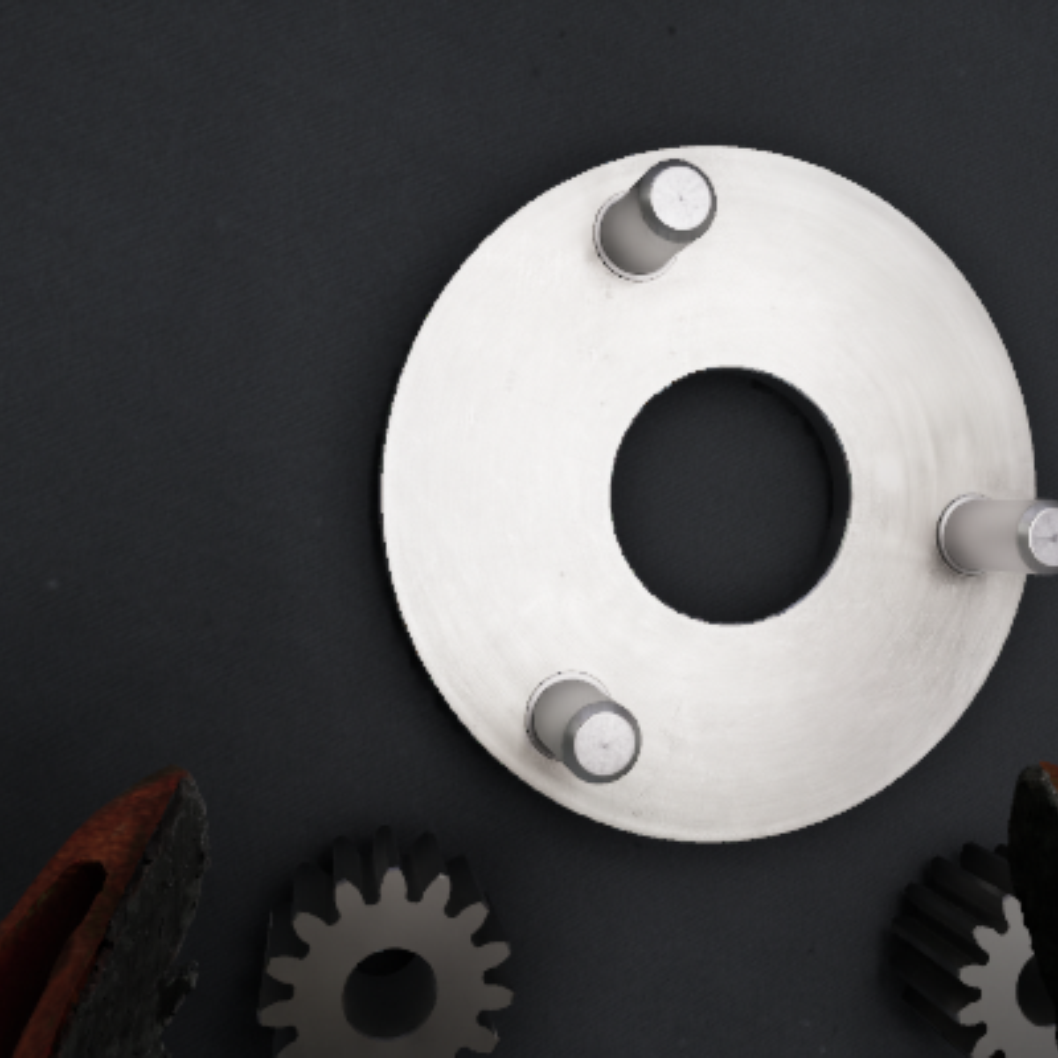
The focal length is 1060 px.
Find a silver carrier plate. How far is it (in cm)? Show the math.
Pixel: (577, 313)
Edges: (468, 254), (946, 732)
Size in the image = √((946 - 468)² + (732 - 254)²) = 676 px
Actual size ≈ 13.7 cm
Depth = focal length × actual size / size in the image = 1060 × 13.7 / 676 = 21.5 cm
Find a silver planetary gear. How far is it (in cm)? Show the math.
Pixel: (445, 905)
Edges: (267, 941), (510, 941)
Size in the image = 510 - 267 = 243 px
Actual size ≈ 4.1 cm
Depth = focal length × actual size / size in the image = 1060 × 4.1 / 243 = 17.9 cm
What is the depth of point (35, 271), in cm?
18.5
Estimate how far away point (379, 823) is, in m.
0.201
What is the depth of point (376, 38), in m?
0.199
